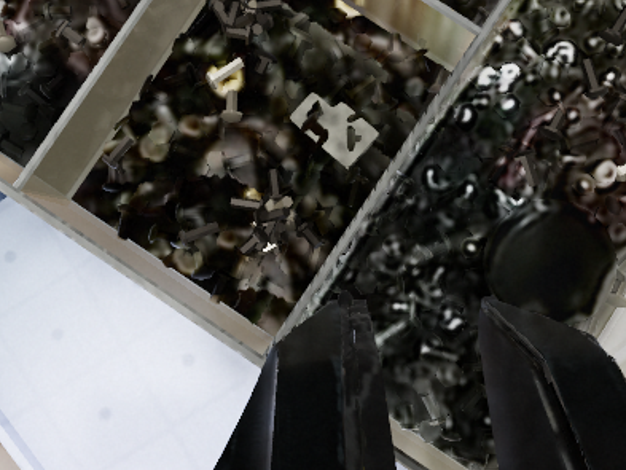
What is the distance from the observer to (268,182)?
5.43 inches

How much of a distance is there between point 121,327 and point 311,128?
54mm

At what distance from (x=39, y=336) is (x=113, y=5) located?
0.065 m

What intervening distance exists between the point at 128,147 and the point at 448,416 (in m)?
0.073

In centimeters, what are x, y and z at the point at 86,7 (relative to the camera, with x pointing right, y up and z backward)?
(-4.1, 4.1, -13.8)

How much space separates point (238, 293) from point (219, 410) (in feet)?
0.087

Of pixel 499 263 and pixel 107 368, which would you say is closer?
pixel 499 263

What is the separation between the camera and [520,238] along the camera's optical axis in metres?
0.128

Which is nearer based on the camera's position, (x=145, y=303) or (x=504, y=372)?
(x=504, y=372)

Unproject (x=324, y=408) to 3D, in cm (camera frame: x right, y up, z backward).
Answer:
(0.1, -1.6, -6.9)

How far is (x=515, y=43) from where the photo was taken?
13.2 centimetres

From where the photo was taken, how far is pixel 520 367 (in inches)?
3.09

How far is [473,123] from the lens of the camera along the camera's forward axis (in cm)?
13.3

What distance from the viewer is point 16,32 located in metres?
0.135

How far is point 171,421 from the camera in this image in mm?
147

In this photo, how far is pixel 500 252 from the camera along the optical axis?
0.128 metres

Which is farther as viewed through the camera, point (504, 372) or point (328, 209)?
point (328, 209)
